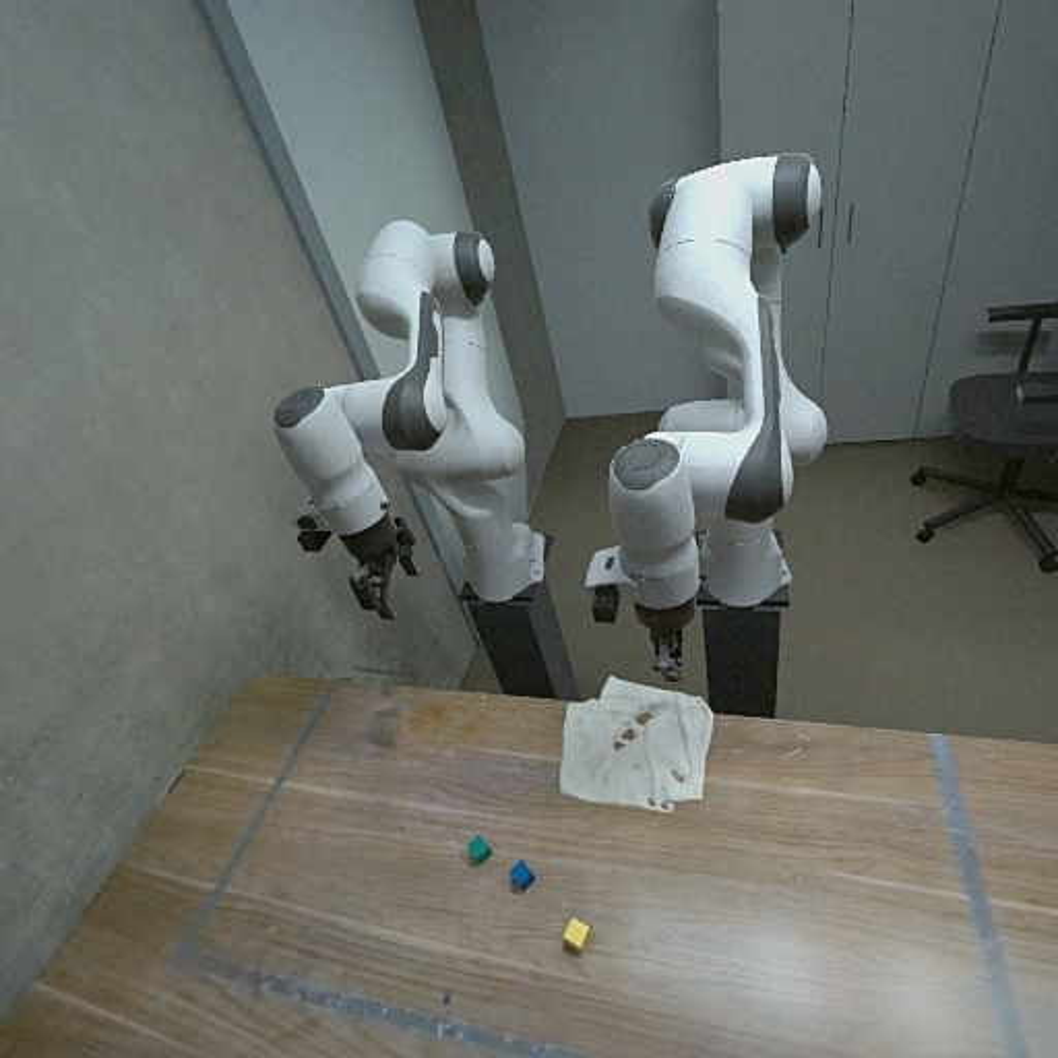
Q1. What's the actual width of the white cloth?
A1. 9in

